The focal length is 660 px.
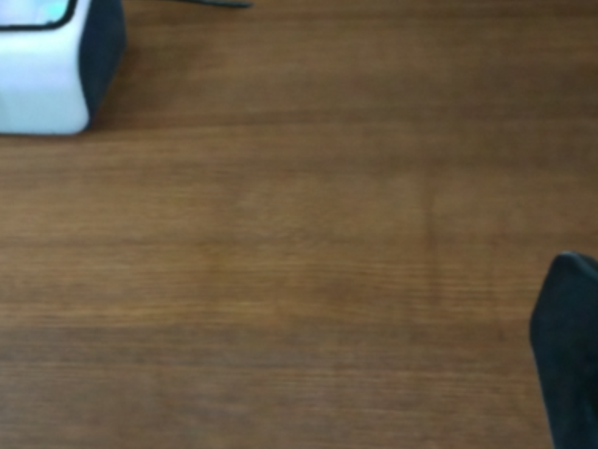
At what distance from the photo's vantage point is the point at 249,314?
0.307m

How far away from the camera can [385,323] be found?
0.986ft

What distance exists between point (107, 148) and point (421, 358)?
229 millimetres

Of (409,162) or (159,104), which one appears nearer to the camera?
(409,162)

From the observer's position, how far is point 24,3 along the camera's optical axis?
1.409ft

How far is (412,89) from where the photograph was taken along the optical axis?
0.426 meters

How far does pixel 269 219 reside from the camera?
0.350m

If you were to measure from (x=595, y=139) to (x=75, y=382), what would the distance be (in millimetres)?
305

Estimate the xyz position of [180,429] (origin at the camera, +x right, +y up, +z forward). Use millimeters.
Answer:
(-48, -84, 268)

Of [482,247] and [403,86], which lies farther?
[403,86]

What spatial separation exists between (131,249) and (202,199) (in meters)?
0.050

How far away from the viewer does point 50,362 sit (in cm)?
29.2

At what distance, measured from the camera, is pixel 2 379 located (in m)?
0.287

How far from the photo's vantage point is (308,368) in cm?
28.6

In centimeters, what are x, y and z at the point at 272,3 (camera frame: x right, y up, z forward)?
(-2.1, 17.5, 51.8)

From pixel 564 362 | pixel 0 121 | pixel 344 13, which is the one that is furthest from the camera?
pixel 344 13

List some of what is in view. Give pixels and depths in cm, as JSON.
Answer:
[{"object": "white barcode scanner", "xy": [56, 78], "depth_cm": 38.0}]

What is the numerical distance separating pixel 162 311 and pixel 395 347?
0.109 metres
